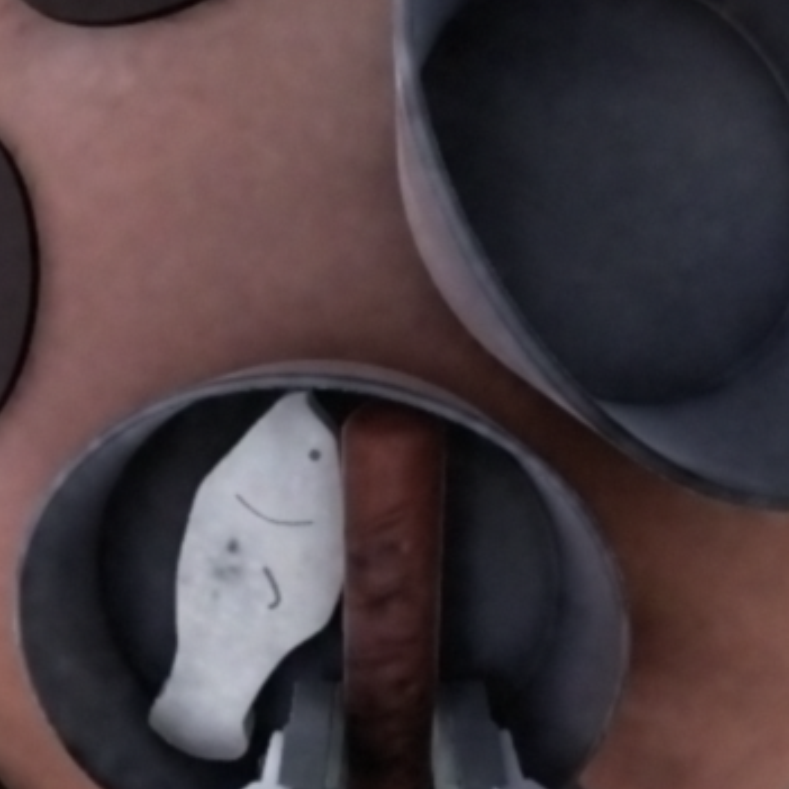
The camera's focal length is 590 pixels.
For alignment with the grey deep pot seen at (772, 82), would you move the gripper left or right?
right
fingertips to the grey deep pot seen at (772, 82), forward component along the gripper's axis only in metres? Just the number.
0.011
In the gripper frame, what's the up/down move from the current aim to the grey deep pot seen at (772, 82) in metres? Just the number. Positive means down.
-0.153
